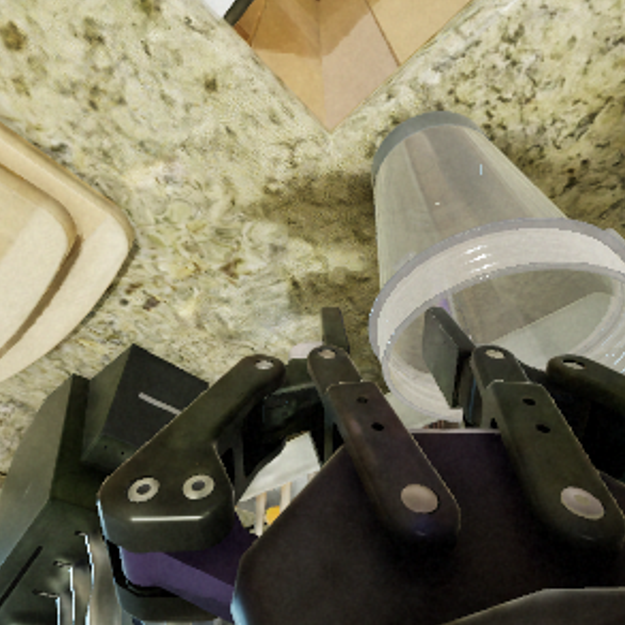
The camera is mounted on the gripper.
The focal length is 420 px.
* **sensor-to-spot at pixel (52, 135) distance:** 0.258 m
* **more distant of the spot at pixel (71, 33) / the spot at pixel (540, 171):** the spot at pixel (540, 171)
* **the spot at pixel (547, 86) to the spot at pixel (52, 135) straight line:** 0.307 m
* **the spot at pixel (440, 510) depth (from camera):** 0.069 m
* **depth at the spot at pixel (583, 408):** 0.119 m
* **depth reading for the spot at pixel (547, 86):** 0.245 m
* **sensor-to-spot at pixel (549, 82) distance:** 0.243 m
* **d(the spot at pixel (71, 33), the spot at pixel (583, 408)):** 0.291 m
